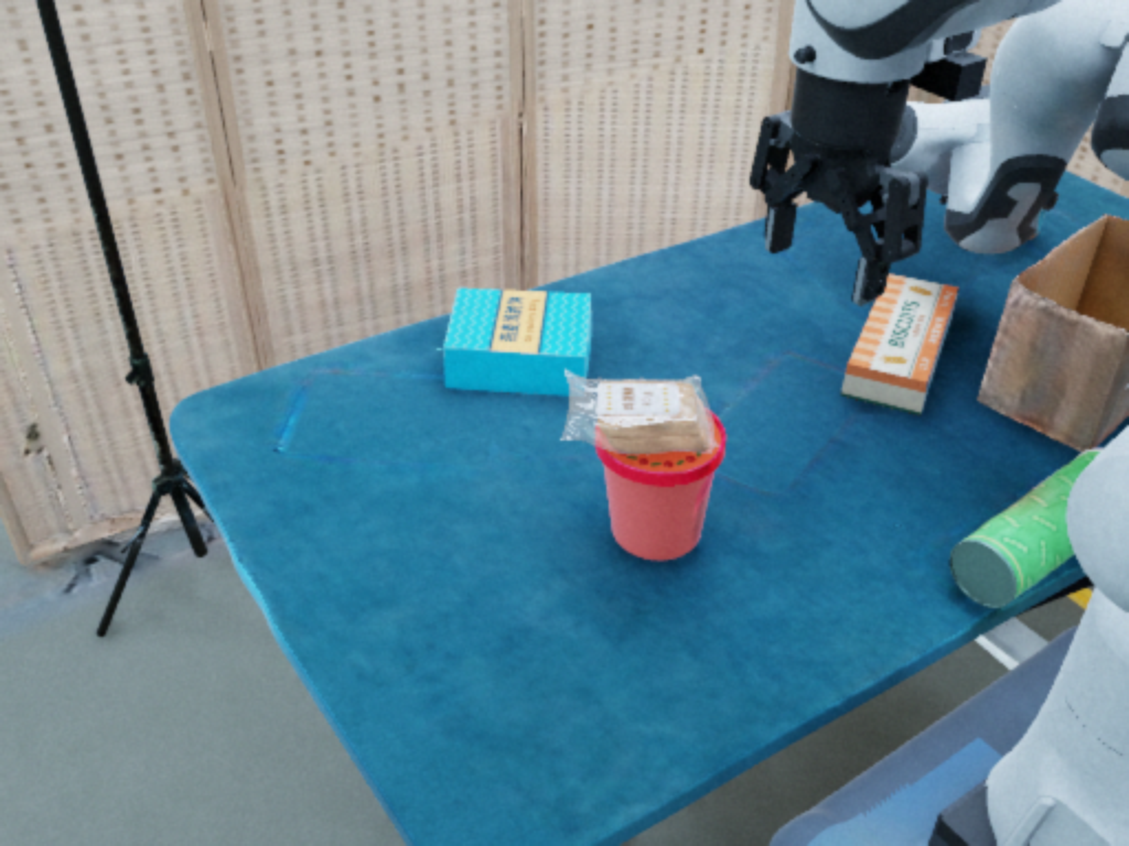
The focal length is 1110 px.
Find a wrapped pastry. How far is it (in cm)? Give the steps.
Position in the image: (649, 430)
Edges: (569, 411), (712, 416)
Span in the image = √((712 - 569)² + (416 - 411)²) = 143 px
Real span ≈ 12.7 cm
Distance = focal length × real span / span in the image = 1110 × 12.7 / 143 = 98.6 cm
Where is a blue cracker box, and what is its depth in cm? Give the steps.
Position in the image: (479, 327)
Edges: (445, 338), (590, 345)
Span in the image = √((590 - 445)² + (345 - 338)²) = 145 px
Real span ≈ 15.9 cm
Distance = focal length × real span / span in the image = 1110 × 15.9 / 145 = 121.7 cm
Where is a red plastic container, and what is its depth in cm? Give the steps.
Position in the image: (633, 525)
Edges: (611, 511), (705, 517)
Span in the image = √((705 - 611)² + (517 - 511)²) = 94 px
Real span ≈ 8.5 cm
Distance = focal length × real span / span in the image = 1110 × 8.5 / 94 = 100.4 cm
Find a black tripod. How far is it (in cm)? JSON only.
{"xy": [170, 470], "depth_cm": 177.6}
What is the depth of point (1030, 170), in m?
1.062
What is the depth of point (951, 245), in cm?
151.0
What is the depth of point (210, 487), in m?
1.094
